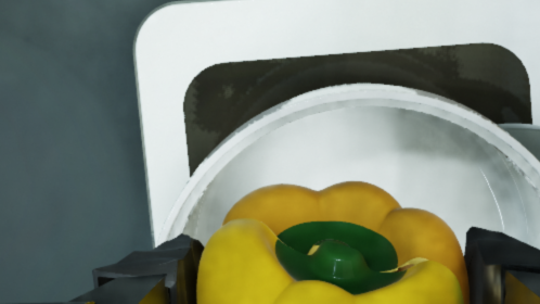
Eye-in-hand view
Aligning the TCP with the surface at [405, 42] requires a shift to the right.
As shown by the wrist cam, the gripper reaches the surface at [405, 42] in aim by moving up.
Lining the jaws up with the surface at [357, 37] requires a translation of 0.010 m to the right and 0.036 m up.
The forward distance from the fingertips along the approach axis to the surface at [405, 42] is 0.092 m.
Relative to the camera, the surface at [357, 37] sits at a depth of 0.251 m.
